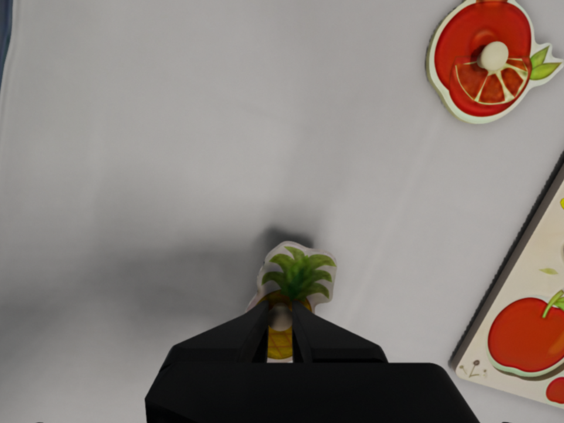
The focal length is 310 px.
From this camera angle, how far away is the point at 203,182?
0.583ft

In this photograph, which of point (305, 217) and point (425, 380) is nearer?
point (425, 380)

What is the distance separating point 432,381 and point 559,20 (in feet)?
0.634

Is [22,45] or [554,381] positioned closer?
[22,45]

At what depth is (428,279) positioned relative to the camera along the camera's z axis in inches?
7.59

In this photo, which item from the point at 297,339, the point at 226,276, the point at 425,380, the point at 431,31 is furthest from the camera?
the point at 226,276

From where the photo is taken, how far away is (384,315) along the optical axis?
19.9 cm

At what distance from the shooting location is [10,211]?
0.182 metres

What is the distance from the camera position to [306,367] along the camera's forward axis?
0.247 ft

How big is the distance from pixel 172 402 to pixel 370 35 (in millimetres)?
174

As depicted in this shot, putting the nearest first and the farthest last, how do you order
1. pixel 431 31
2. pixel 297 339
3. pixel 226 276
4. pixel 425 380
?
pixel 425 380 → pixel 297 339 → pixel 431 31 → pixel 226 276

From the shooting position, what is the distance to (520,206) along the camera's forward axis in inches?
7.14

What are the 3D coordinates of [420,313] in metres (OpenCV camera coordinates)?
(0.088, 0.064, 0.199)

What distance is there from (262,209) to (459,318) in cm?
14.3

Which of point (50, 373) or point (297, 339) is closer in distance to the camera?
point (297, 339)

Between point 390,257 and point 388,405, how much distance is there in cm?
13.1

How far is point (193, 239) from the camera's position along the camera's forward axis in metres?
0.186

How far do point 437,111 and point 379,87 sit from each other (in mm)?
35

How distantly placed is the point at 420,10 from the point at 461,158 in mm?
80

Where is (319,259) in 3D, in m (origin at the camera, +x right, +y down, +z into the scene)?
(0.018, 0.023, 0.151)

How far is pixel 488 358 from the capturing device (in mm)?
203

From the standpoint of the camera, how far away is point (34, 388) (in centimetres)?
21.2

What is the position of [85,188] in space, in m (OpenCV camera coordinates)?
(-0.112, -0.013, 0.179)
